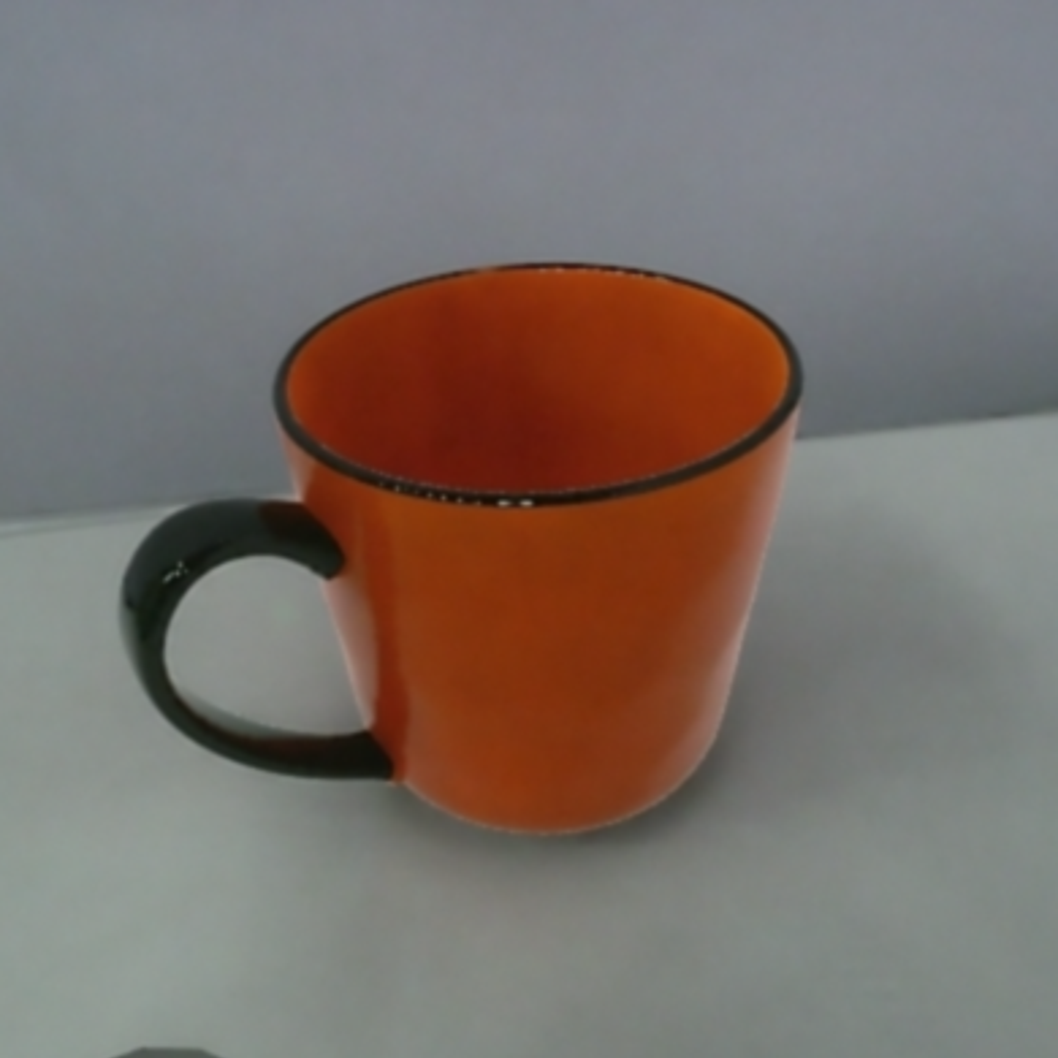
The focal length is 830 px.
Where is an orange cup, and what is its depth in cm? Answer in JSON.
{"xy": [500, 609], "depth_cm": 12.2}
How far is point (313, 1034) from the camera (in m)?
0.144
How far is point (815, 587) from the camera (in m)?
0.229
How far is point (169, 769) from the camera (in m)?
0.189
